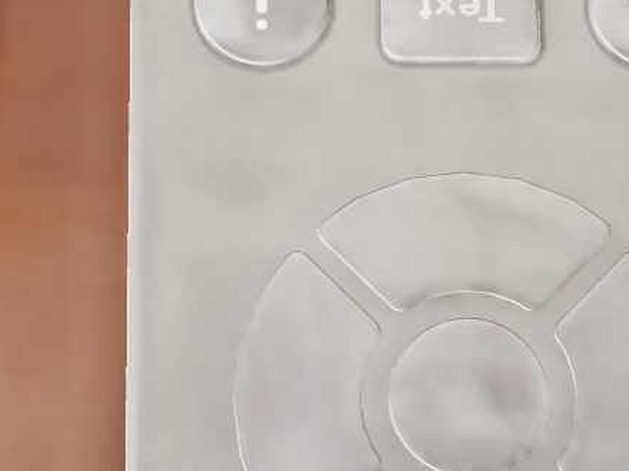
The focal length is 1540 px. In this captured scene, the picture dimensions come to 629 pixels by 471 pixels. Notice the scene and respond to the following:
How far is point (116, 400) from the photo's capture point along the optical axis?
0.139 meters

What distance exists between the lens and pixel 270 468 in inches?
3.88

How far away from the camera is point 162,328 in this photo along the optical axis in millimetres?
101

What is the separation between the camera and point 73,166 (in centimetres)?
14.5

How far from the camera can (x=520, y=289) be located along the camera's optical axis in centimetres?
10.2

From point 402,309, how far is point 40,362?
50mm

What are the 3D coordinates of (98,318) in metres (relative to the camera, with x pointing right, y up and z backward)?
(-0.020, -0.008, -0.141)

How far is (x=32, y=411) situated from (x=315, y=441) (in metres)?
0.047

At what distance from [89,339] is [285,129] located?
0.044 meters

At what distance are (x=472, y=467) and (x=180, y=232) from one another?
25 mm

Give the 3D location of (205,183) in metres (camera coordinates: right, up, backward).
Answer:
(-0.007, 0.003, -0.103)

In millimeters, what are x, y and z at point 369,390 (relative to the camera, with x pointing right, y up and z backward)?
(4, -10, -100)

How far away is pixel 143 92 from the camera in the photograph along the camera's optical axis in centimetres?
10.5

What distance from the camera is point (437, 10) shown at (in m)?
0.106

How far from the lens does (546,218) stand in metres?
0.103

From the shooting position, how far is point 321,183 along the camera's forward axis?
0.103 m

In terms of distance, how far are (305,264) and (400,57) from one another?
1.6 centimetres
